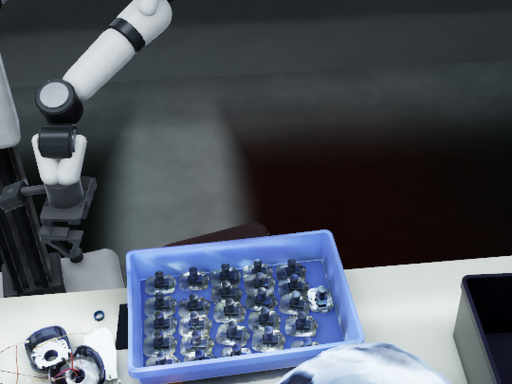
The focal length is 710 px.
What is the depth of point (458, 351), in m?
1.235
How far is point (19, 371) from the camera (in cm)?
119.9
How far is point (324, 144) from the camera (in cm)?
284.8
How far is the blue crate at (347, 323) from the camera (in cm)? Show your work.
Physical size ≈ 39.2 cm
Edge pixels: (128, 319), (349, 290)
Size in pixels = √((349 - 128)² + (319 - 290)²) = 223 px
Distance from the camera = focal length · physical size / size in pixels = 710 · 39.2 / 223 = 124.8 cm
